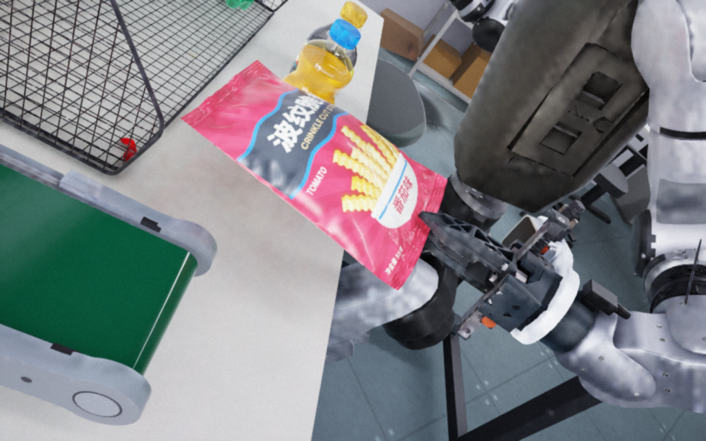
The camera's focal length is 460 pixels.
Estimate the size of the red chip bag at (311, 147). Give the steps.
True size ≈ 19.6 cm
Opposite edges: (229, 81), (426, 239)
Size in the image = sqrt((426 - 229)^2 + (239 - 81)^2) = 253 px
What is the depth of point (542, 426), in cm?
106.8
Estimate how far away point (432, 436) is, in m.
1.369
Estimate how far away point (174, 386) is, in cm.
29.4
